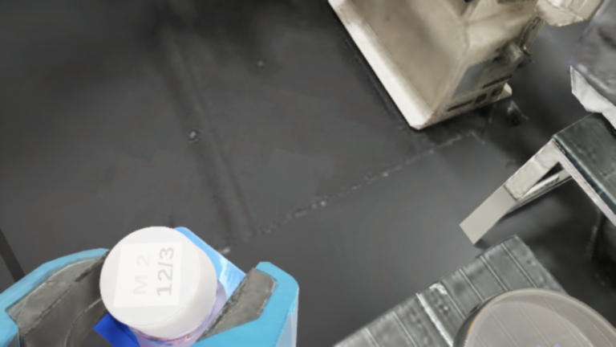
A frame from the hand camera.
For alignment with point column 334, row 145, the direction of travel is right.
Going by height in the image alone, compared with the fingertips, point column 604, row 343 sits lower.
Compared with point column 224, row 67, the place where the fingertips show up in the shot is lower.
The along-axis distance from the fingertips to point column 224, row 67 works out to 322 millimetres.
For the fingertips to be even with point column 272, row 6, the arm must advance 405 millimetres.
